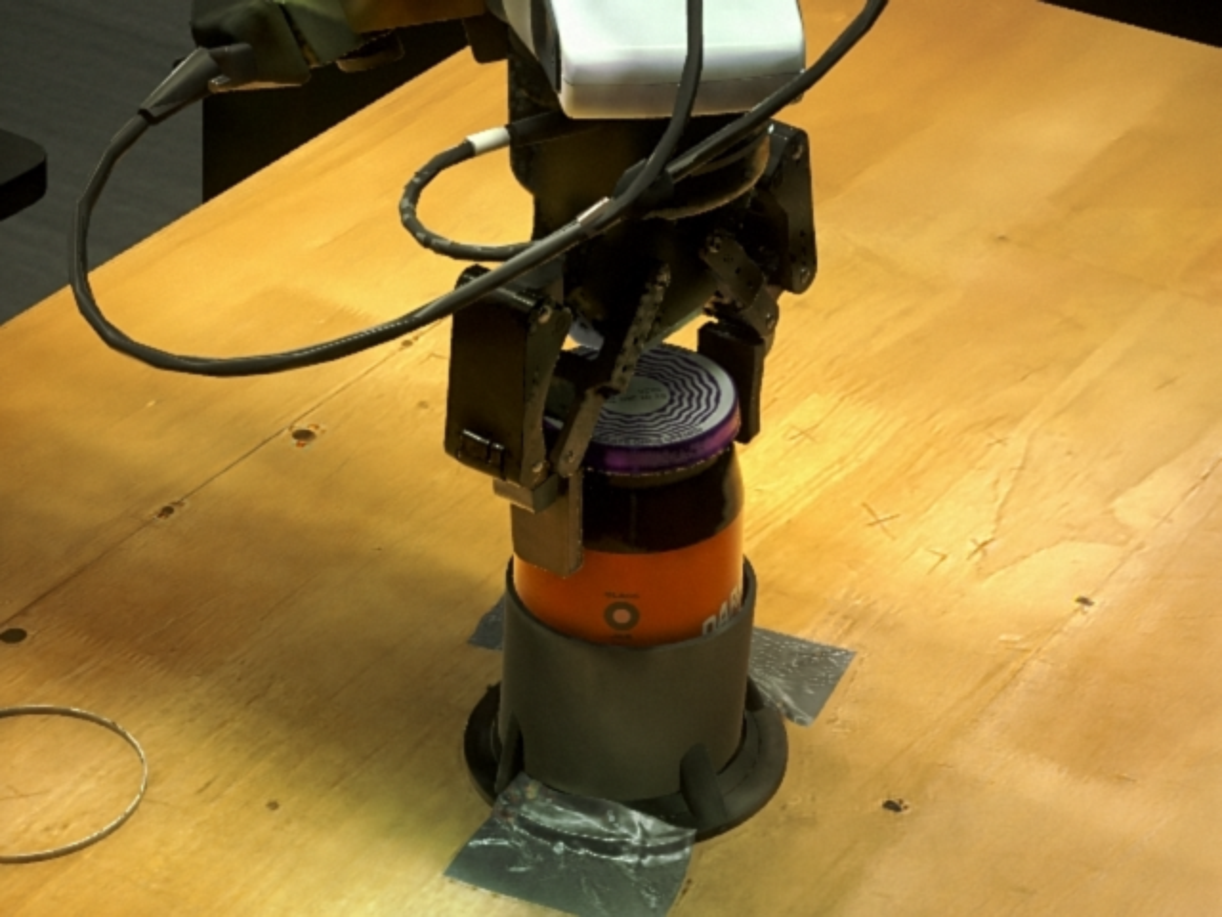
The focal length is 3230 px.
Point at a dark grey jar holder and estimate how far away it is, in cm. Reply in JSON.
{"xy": [569, 795], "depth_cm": 101.6}
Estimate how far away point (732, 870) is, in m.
1.00
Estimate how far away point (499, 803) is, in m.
1.02
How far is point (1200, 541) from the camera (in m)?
1.16
